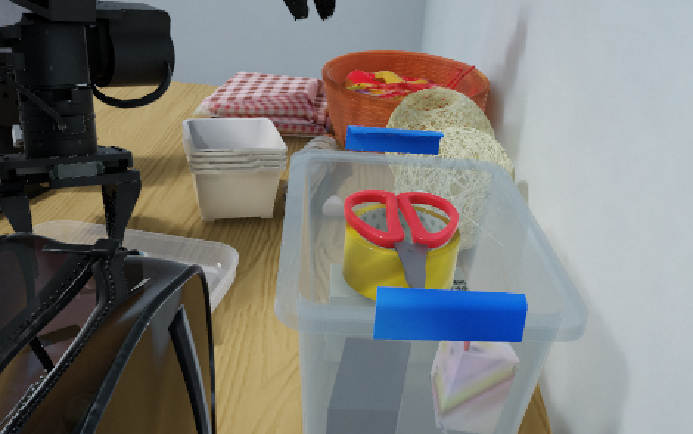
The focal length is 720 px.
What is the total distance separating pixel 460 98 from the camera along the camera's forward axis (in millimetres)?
822

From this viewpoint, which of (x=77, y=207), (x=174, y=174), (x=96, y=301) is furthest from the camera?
(x=174, y=174)

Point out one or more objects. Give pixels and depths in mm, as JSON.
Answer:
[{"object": "small white container", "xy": [249, 167], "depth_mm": 750}, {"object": "red scissors", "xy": [412, 273], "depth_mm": 483}, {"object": "box", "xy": [398, 378], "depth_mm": 428}]

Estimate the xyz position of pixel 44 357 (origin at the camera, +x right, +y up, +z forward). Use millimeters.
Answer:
(-159, -74, 389)

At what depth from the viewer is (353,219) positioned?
0.545 meters

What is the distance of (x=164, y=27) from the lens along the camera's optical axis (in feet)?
2.131

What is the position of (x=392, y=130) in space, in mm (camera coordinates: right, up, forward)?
(40, 73, 608)

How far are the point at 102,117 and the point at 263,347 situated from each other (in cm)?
58.4

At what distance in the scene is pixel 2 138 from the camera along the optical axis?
2.521ft

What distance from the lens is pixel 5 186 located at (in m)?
0.591

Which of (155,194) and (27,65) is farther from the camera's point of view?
(155,194)

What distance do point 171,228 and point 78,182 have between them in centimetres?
16.6

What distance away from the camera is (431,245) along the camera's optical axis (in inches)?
20.72

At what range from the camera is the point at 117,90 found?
1152mm

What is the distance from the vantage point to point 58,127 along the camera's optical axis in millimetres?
582

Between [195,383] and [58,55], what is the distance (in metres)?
0.379

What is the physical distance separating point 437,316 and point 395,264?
0.472ft

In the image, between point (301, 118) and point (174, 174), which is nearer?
point (174, 174)
